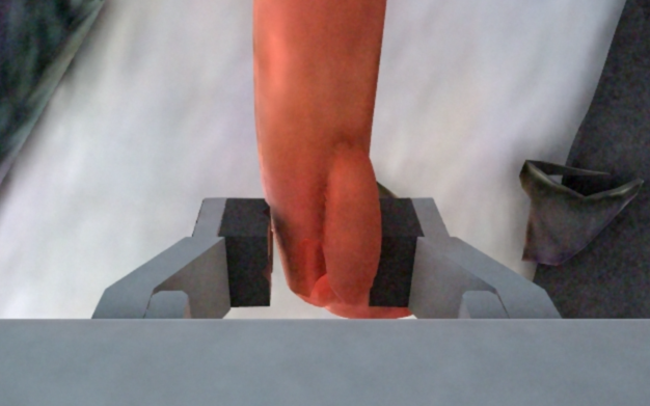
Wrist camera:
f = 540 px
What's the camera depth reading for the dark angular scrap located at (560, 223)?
19.0 cm

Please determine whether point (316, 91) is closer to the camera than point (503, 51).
Yes

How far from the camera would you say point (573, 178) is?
20.1 cm

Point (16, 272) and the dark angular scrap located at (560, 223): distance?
20.6 cm

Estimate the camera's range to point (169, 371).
6.2 cm

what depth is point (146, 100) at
20.7 cm

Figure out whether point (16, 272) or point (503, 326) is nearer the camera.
Point (503, 326)

